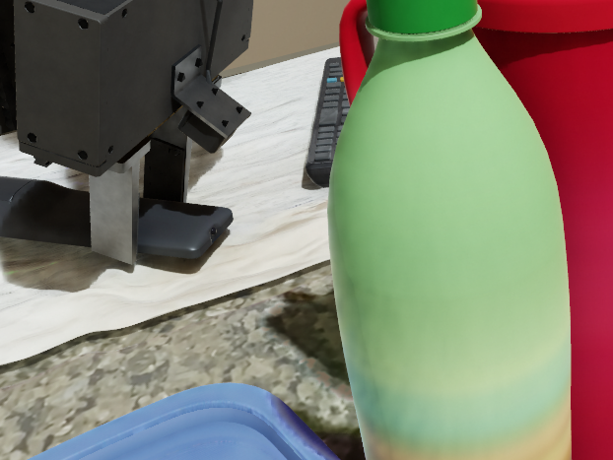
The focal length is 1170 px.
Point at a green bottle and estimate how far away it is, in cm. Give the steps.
Pixel: (442, 272)
Opposite edges: (330, 261), (564, 239)
Apparent span = √((564 − 330)² + (261 − 239)²) = 235 px
Physical span ≈ 6.7 cm
Depth = focal length × physical span ÷ apparent span = 1170 × 6.7 ÷ 235 = 33.4 cm
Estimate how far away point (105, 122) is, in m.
0.535
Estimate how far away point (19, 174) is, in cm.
75.9
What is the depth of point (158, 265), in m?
0.645
